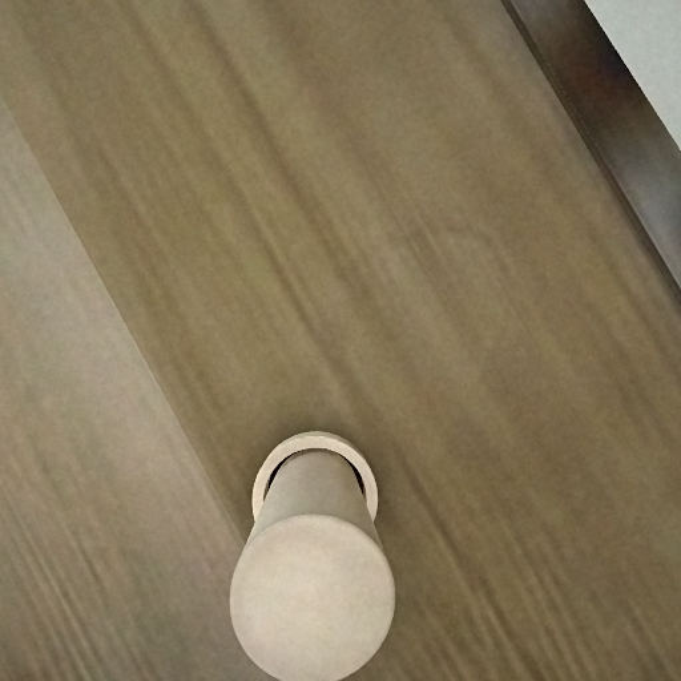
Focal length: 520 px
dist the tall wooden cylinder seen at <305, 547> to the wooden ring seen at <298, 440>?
Estimated: 3.0 inches.
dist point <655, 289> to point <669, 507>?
Estimated: 3.1 inches.
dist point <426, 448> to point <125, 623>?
Estimated: 4.6 inches.
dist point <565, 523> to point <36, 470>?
Estimated: 7.2 inches.
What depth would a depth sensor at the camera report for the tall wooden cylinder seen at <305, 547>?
About 3.6 inches.
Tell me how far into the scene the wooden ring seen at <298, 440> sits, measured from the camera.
Its depth is about 6.5 inches.
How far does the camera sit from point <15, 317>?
I'd estimate 7.1 inches.
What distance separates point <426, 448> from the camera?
7.2 inches.
